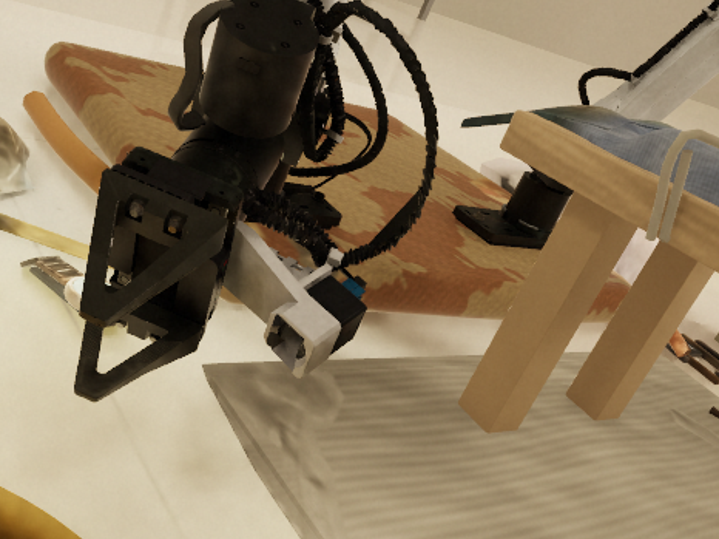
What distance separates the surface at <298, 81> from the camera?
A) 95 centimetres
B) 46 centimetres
B
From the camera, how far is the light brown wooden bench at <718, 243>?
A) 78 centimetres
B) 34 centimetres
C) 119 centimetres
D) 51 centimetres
D
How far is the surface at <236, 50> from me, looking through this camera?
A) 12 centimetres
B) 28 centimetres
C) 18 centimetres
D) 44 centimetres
D
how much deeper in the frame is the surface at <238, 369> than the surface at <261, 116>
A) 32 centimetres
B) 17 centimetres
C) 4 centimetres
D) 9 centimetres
B
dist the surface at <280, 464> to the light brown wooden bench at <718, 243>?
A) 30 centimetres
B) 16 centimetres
A
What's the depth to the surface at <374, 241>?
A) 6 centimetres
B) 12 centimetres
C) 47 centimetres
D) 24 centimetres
C
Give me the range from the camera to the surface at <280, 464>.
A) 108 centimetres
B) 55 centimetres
B
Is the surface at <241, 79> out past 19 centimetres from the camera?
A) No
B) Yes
B
